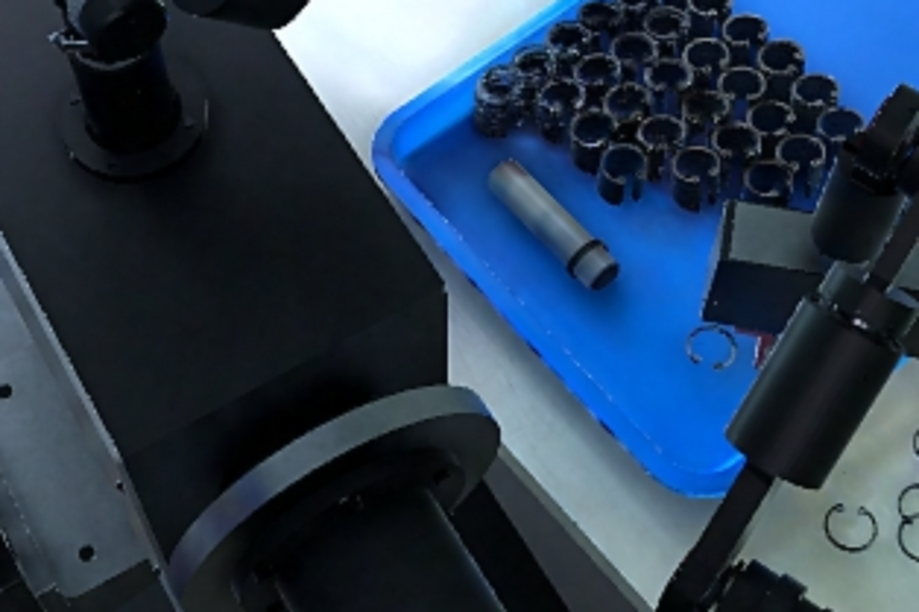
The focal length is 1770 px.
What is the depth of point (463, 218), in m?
1.36
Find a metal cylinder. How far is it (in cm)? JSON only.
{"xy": [583, 265], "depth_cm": 129.9}
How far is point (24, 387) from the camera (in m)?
1.08
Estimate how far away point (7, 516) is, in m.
1.03
